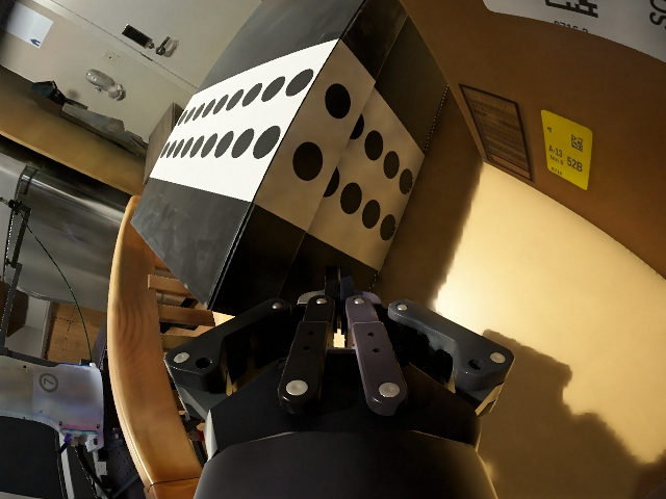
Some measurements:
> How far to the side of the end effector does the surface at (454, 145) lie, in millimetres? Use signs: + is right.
94
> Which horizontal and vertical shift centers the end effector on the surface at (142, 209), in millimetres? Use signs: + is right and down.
-189, -25
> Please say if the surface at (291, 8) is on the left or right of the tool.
left
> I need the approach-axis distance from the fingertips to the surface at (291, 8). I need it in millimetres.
115
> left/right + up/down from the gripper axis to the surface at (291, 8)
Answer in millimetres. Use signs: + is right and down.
-39, -204
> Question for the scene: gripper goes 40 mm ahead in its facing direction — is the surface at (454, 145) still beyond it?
yes
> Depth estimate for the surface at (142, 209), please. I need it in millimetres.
260
